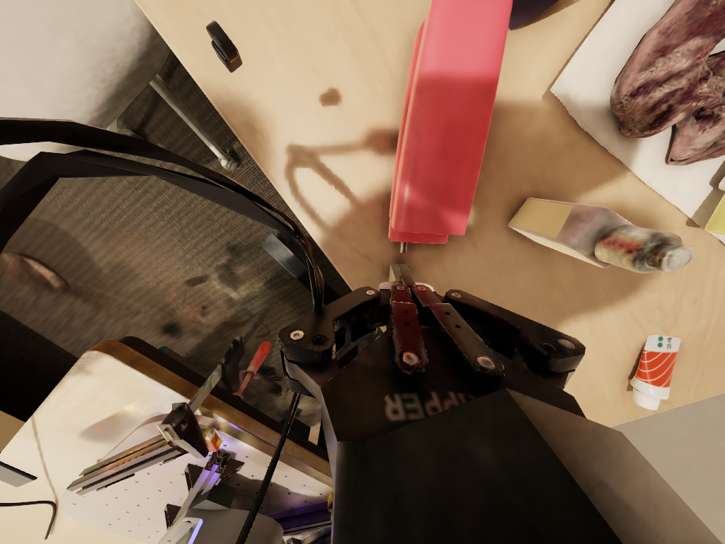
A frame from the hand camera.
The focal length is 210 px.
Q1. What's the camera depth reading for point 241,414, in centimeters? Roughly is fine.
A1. 33 cm.

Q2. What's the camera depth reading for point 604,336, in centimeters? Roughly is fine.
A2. 20 cm.

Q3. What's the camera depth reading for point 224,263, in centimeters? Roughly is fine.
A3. 100 cm.

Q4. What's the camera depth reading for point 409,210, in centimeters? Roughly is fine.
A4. 11 cm.

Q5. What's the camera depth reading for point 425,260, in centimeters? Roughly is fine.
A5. 17 cm.

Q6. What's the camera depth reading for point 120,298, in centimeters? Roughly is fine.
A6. 107 cm.

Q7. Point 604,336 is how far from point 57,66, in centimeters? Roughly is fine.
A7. 84 cm.

